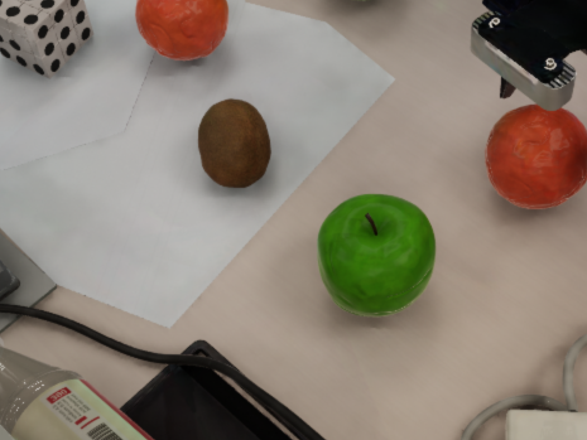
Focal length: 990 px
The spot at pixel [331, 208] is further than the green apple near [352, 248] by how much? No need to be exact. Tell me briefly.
11 cm behind.
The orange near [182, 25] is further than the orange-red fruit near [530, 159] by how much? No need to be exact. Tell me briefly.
10 cm behind.
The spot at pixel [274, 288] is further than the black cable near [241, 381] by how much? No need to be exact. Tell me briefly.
9 cm behind.
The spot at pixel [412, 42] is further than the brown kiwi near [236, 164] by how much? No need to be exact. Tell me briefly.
12 cm behind.
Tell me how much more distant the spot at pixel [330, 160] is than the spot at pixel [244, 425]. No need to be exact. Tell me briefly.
Around 13 cm deeper.
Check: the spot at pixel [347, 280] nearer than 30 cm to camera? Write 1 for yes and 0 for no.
0
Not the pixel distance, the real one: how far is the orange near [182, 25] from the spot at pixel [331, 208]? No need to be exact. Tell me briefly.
Around 19 cm.
